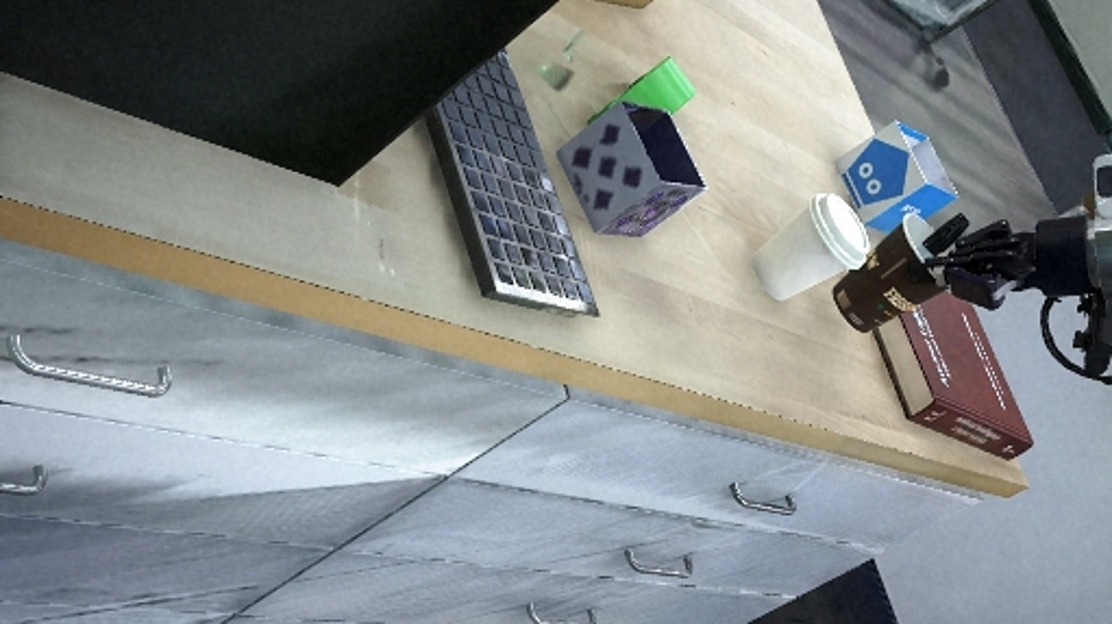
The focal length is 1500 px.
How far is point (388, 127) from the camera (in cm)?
95.7
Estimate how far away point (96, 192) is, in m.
0.818
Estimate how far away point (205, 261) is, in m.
0.868
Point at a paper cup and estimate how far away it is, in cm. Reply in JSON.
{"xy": [867, 294], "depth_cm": 149.2}
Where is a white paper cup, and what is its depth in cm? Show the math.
Position in the image: (812, 261)
Opposite edges: (777, 233), (811, 286)
Span in the image = √((811 − 777)² + (286 − 233)²) = 63 px
True span ≈ 6.1 cm
Distance = focal length × true span ÷ span in the image = 1500 × 6.1 ÷ 63 = 145.2 cm
